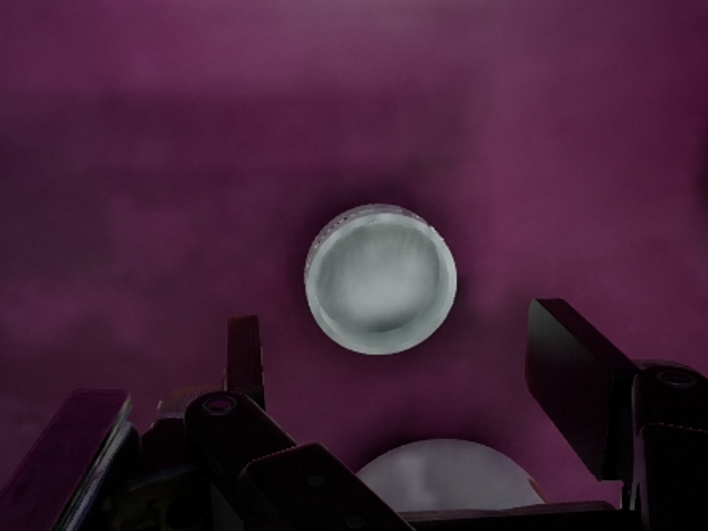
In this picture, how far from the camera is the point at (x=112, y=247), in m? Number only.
0.200
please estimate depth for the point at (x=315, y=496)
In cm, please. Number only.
9.2
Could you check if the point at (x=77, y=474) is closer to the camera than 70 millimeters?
nope
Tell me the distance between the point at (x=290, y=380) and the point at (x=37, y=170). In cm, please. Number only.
9.1
